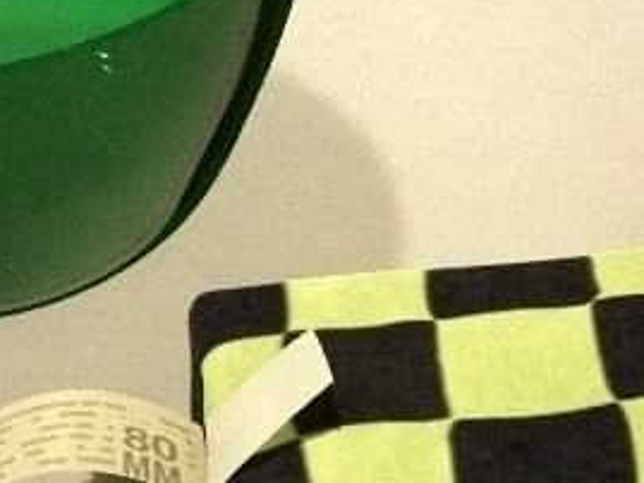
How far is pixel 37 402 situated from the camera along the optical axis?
65.3 centimetres

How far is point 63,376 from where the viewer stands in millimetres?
789

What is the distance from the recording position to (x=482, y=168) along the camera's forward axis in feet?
2.726

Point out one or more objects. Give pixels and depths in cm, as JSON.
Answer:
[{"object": "checkered cube", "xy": [441, 465], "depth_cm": 63.5}]

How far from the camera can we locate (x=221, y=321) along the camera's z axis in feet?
2.188

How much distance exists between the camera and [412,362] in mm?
655

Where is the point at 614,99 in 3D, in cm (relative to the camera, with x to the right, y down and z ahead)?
(5.9, -2.9, 84.6)

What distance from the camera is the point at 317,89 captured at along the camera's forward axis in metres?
0.856

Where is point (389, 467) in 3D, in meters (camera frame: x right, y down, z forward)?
(0.010, 0.034, 0.634)

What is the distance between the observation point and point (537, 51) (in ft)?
2.826

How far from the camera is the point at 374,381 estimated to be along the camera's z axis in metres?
0.651
